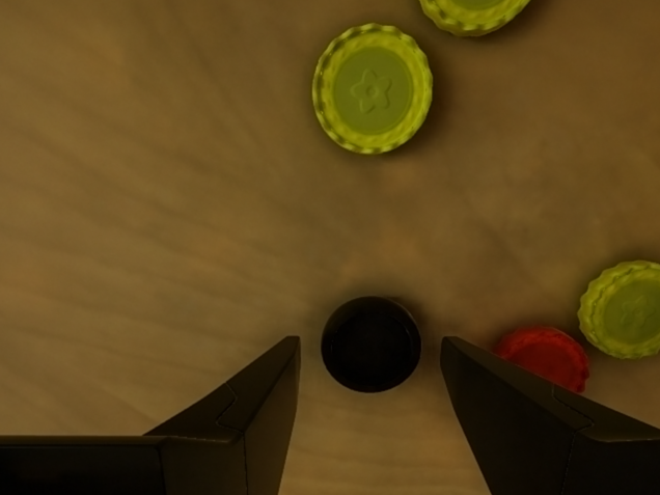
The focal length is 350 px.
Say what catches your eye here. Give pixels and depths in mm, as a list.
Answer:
- yellow disc (382, 104): 94 mm

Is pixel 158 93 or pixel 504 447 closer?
pixel 504 447

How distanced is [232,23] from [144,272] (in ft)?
0.254

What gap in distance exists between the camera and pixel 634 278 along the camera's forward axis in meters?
0.106

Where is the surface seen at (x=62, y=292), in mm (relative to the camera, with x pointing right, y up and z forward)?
(-86, -14, 113)

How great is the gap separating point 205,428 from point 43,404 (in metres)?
0.108

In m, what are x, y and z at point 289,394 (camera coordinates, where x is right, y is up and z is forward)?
(-0.010, -0.036, 0.085)

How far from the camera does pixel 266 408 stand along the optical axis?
0.219ft

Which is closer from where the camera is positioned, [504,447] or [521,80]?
[504,447]

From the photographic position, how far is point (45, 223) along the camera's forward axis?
10.7 centimetres

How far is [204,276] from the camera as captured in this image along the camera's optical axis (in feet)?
0.366

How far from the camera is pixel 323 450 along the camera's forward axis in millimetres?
127

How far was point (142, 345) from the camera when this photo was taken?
0.117 metres

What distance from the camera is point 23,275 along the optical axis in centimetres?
11.1

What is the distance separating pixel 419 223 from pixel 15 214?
12.4cm

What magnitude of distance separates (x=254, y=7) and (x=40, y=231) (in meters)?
0.092

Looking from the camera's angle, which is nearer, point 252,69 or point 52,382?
point 252,69

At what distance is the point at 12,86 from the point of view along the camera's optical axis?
3.87 inches
